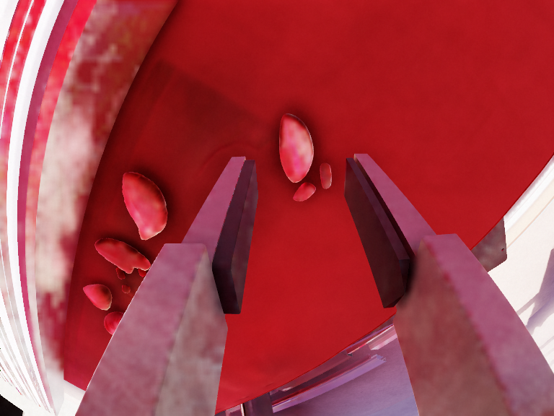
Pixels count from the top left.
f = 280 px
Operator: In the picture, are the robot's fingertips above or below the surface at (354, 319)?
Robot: In the picture, the robot's fingertips are above the surface at (354, 319).
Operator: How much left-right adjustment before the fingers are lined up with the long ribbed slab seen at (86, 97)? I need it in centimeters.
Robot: I'd say 7.1cm to the left.
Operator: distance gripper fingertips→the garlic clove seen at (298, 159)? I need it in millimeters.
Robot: Around 27mm, I'd say.
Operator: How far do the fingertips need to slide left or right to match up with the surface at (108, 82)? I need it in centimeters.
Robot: My estimate is 6.9cm to the left.
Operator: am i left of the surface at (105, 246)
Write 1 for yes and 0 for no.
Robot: 0
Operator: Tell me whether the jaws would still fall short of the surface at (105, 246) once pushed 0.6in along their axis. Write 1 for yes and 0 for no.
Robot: 1
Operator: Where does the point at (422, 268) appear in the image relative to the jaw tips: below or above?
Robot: In the image, the point at (422, 268) is below the jaw tips.
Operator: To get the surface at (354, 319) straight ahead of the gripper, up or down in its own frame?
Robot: It's down.
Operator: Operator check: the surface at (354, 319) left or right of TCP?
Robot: Right, judging by the image.
